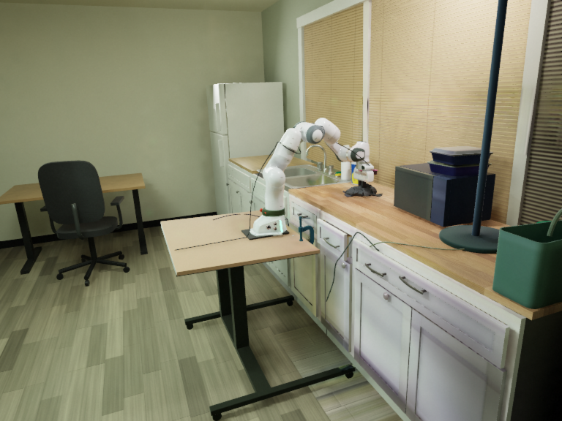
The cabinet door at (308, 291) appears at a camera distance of 2.73 m.
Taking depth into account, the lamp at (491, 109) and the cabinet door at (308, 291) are 1.64 m apart.
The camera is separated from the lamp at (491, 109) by 1.59 m.
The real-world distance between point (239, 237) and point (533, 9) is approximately 1.78 m.
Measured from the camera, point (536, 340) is 1.26 m away.
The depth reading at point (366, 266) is 1.90 m.
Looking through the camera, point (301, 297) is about 2.84 m away.
